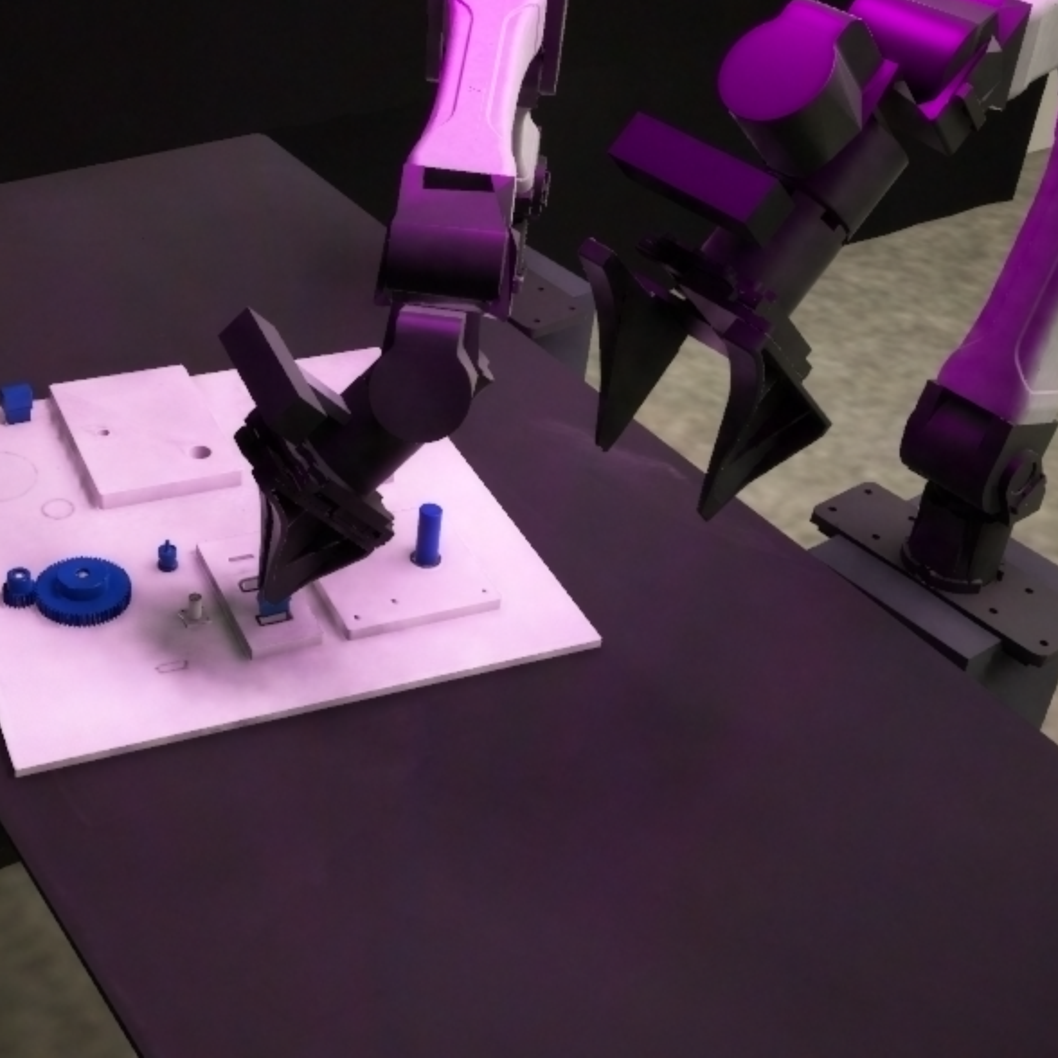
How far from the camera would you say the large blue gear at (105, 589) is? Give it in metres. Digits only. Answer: 1.147
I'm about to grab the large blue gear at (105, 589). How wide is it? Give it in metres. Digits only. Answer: 0.062
